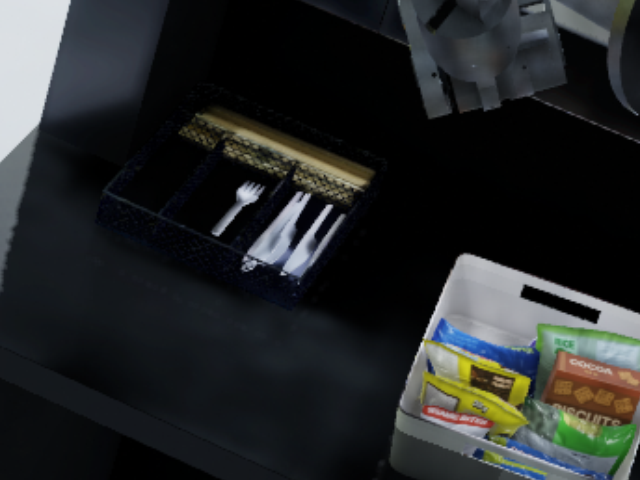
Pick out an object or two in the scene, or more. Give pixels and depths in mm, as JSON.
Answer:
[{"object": "knife", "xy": [307, 250], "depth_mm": 4119}, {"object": "green snack bag", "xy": [546, 436], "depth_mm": 3822}, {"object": "fork", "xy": [246, 200], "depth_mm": 4172}, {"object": "yellow snack bag", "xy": [458, 399], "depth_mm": 3817}, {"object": "black utensil rack", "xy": [138, 200], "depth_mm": 4119}]

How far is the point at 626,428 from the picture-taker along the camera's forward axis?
12.611 ft

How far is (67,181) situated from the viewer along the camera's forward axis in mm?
4125

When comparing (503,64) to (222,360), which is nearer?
(503,64)

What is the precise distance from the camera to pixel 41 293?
154.87 inches

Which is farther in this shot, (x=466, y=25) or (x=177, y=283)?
(x=177, y=283)

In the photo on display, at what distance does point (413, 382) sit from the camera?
12.761 feet

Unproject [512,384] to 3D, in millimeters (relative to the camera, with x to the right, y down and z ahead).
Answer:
(207, 155, 3831)

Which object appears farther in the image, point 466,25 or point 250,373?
point 250,373

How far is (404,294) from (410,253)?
0.086 m

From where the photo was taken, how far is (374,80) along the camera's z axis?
4.301 m

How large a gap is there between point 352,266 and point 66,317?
390mm

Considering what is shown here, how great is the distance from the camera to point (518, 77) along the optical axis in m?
3.591

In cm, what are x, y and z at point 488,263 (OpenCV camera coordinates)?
(19.1, 2.6, 404.5)

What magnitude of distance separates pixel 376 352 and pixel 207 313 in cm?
19.6

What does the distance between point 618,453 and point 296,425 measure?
0.348 meters

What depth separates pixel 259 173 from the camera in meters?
4.228

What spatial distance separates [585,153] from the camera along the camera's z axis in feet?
13.916
